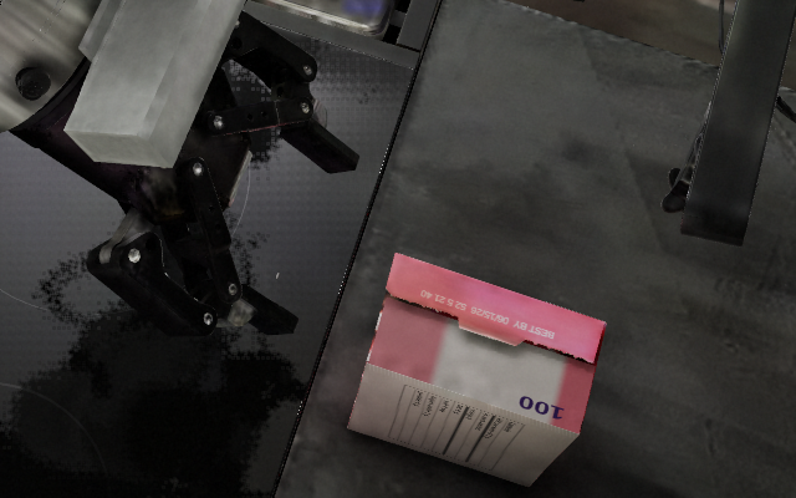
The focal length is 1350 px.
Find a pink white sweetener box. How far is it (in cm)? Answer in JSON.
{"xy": [493, 408], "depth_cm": 73.3}
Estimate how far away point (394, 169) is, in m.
0.938
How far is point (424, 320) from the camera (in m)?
0.739
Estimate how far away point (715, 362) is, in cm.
90.7
